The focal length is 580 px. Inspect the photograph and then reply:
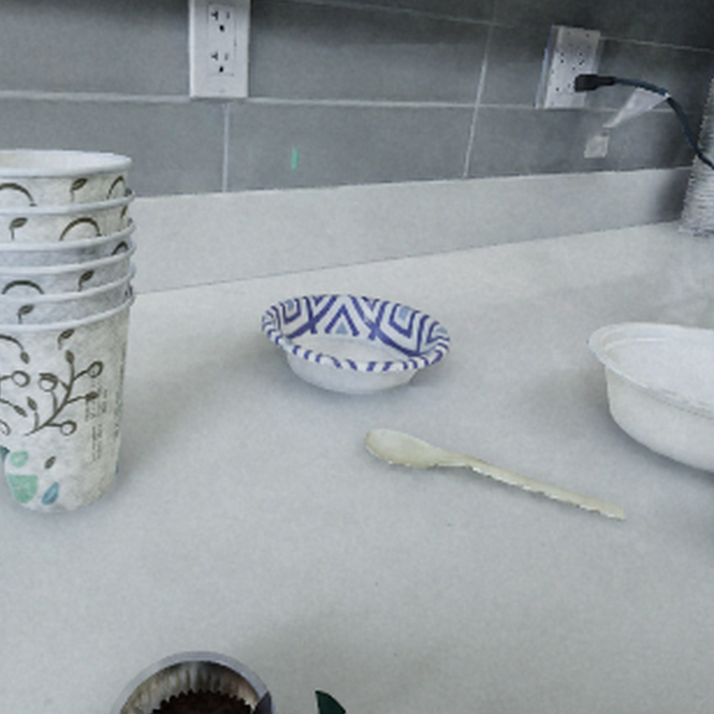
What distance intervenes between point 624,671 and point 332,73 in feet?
2.070

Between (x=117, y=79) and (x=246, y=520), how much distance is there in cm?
45.2

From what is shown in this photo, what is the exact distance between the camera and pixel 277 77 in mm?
630

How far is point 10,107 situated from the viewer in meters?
0.463

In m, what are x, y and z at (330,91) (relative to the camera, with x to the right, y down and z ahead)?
(-0.040, -0.322, 0.683)

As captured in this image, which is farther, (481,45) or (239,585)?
(481,45)

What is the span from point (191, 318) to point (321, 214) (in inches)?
9.83

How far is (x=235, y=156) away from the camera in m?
0.633

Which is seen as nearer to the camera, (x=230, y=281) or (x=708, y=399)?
(x=708, y=399)

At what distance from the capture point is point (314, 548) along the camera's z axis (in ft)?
0.984

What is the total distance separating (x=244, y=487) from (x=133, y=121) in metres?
0.413

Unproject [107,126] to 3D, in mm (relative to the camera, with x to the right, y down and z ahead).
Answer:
(-253, -234, 527)

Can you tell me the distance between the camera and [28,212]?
0.208 m

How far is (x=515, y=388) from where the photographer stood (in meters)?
0.501

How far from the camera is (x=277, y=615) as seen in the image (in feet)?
0.850

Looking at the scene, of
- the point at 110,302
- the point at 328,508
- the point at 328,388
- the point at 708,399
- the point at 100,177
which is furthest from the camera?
the point at 708,399

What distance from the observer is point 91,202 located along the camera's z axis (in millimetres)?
228
